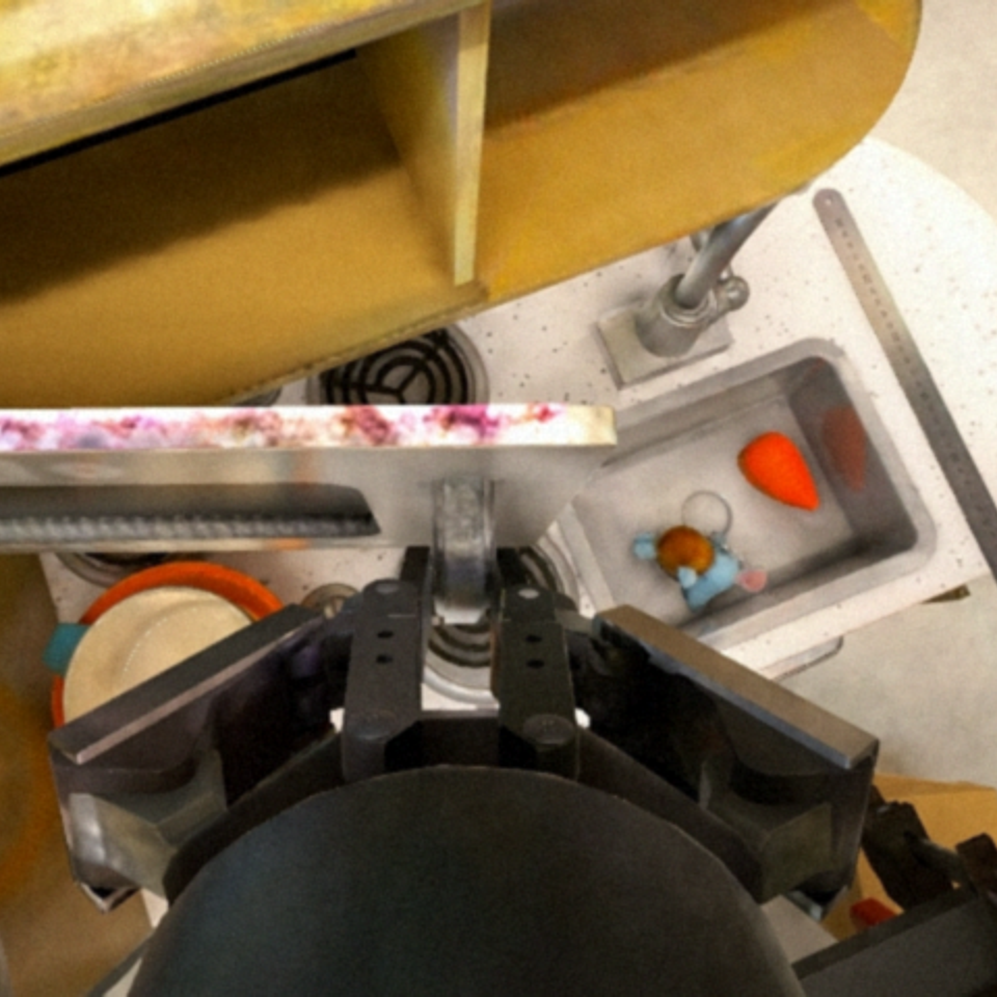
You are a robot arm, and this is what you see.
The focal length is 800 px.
In your own frame, how far and which ways do you need to move to touch the faucet? Say it as you would aloud. -> Right fifteen centimetres, up nine centimetres, forward twenty-eight centimetres
